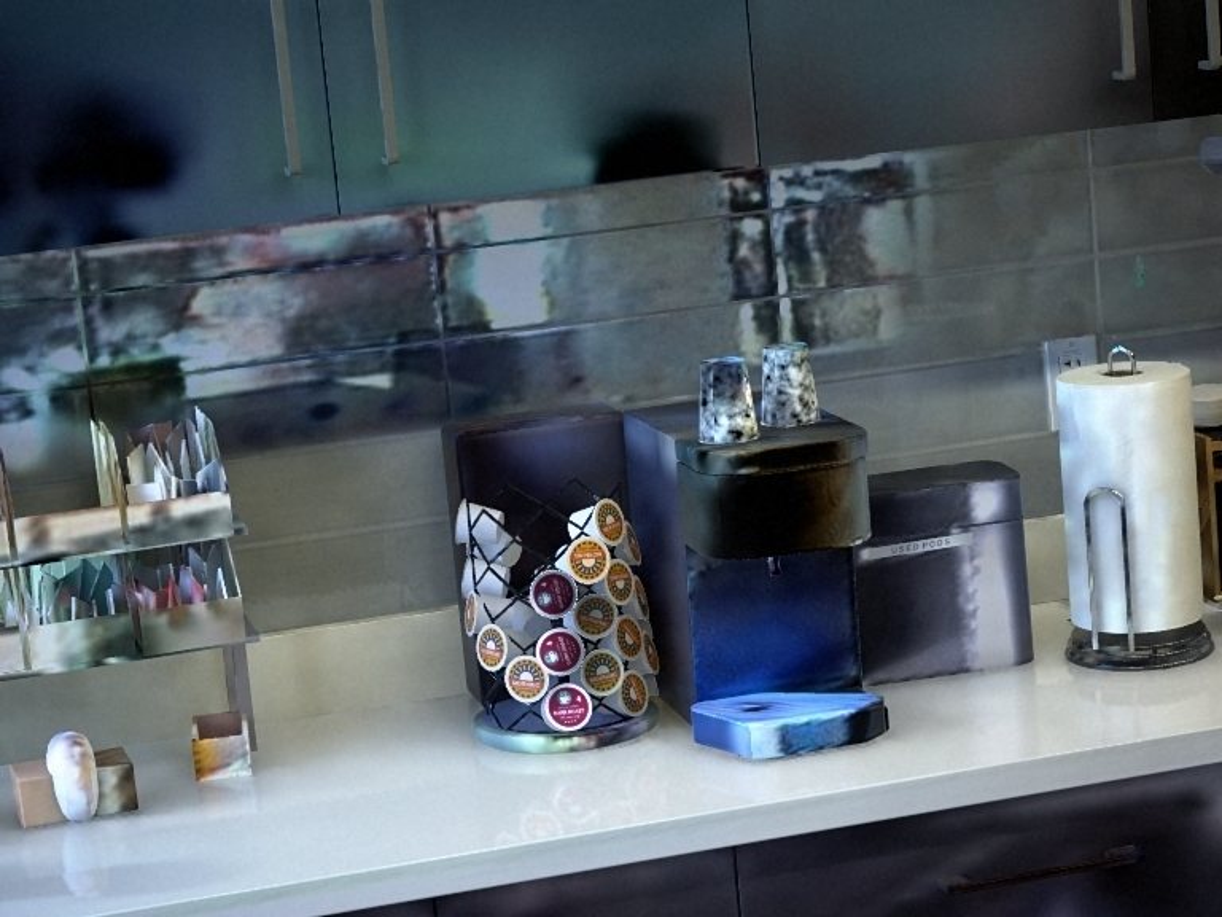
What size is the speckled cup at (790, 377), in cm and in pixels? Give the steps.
True size ≈ 9.0 cm
Opposite edges: (790, 342), (790, 426)
Apparent size = 426 - 342 = 84 px
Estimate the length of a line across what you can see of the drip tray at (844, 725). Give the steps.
True size ≈ 20.3 cm
Opposite edges: (694, 736), (885, 726)
Apparent size = sqrt((885 - 694)^2 + (736 - 726)^2) = 191 px
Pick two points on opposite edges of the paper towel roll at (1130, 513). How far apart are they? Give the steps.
True size ≈ 30.4 cm
Opposite edges: (1122, 361), (1138, 633)
Apparent size = sqrt((1138 - 1122)^2 + (633 - 361)^2) = 272 px
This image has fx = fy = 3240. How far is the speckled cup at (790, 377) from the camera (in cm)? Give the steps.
Depth = focal length * true size / apparent size = 3240 * 9.0 / 84 = 347.1 cm
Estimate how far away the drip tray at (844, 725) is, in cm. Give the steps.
Depth = focal length * true size / apparent size = 3240 * 20.3 / 191 = 344.4 cm
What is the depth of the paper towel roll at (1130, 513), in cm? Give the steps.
Depth = focal length * true size / apparent size = 3240 * 30.4 / 272 = 362.1 cm
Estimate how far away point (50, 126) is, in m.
3.21
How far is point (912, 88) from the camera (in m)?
3.43
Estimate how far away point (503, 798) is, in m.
3.33
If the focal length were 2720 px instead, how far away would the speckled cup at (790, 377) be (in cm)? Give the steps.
Depth = focal length * true size / apparent size = 2720 * 9.0 / 84 = 291.4 cm
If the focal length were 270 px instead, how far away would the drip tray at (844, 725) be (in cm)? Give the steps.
Depth = focal length * true size / apparent size = 270 * 20.3 / 191 = 28.7 cm
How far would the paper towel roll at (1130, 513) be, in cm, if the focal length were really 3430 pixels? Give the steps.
Depth = focal length * true size / apparent size = 3430 * 30.4 / 272 = 383.4 cm
